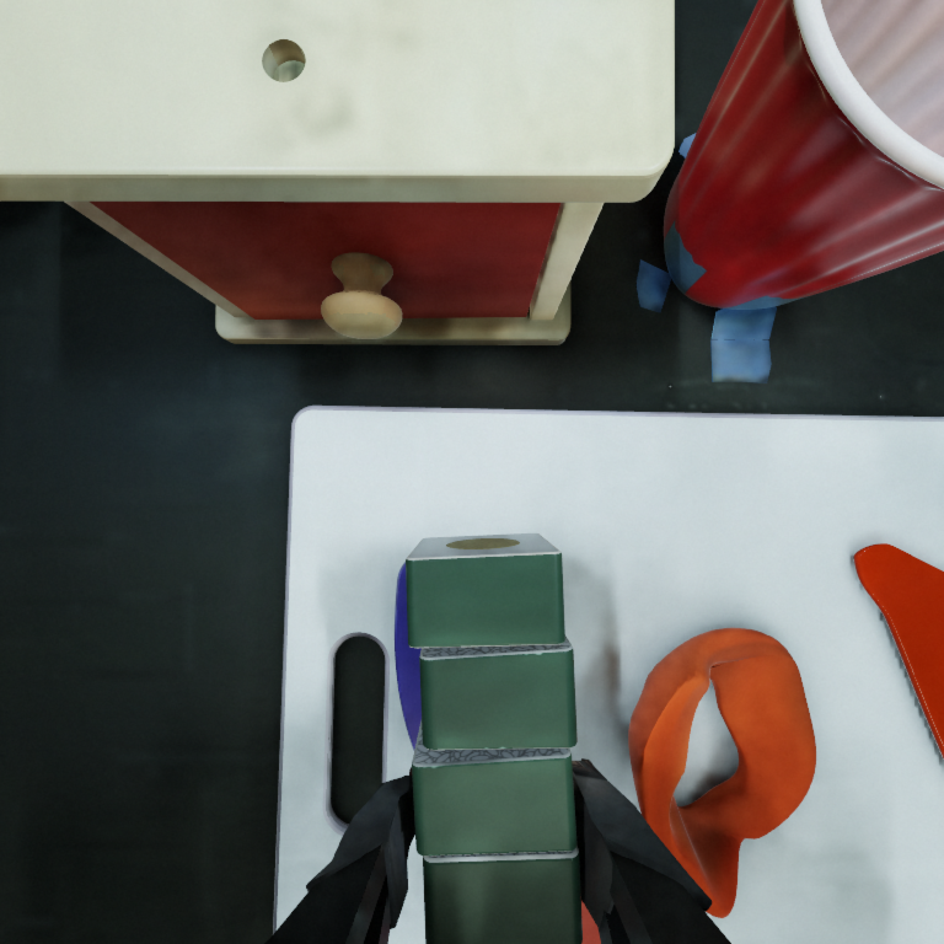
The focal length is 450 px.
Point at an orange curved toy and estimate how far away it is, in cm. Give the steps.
Location: (765, 669)
Opposite edges: (635, 707), (795, 810)
Span in pixels = √((795 − 635)² + (810 − 707)²) = 190 px
Real span ≈ 7.4 cm
Depth = focal length × real span ÷ span in pixels = 450 × 7.4 ÷ 190 = 17.5 cm
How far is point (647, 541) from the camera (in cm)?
18.8
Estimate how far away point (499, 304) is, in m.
0.17
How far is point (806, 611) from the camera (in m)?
0.19
